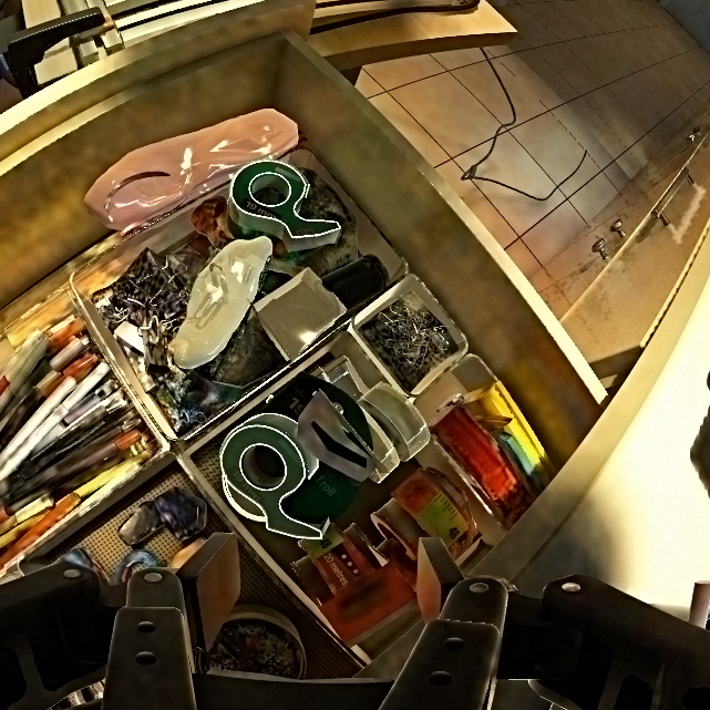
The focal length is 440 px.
closest to lens, pixel column 45, row 410 or pixel column 517, row 467	Pixel column 45, row 410
farther from camera (pixel column 88, row 342 vs pixel column 435, row 137)	Pixel column 435, row 137
closer one (pixel column 484, row 595, the tape packaging at column 436, row 507)	Pixel column 484, row 595
depth reading for pixel column 703, row 426	7.9 in
Distance (pixel column 88, row 342, the tape packaging at column 436, row 507)	11.3 in
pixel column 435, row 137 → pixel column 484, row 595 length	61.9 in
depth to pixel column 566, row 473	7.8 in
